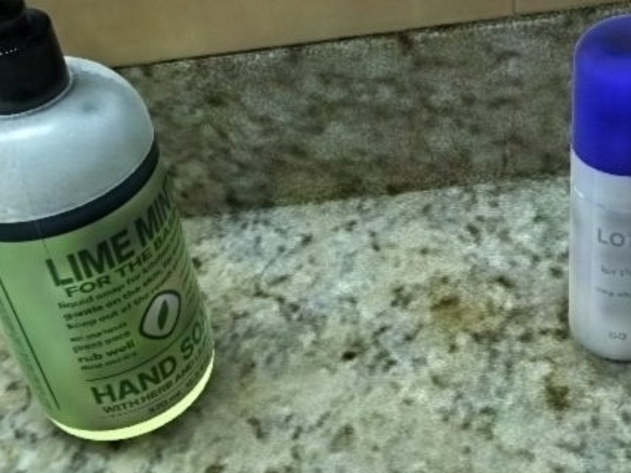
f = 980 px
range to the surface at (302, 336) (inches) = 14.8
camera range to the green soap bottle at (98, 220) (inches) = 11.2
the surface at (2, 362) depth (inches) = 15.3
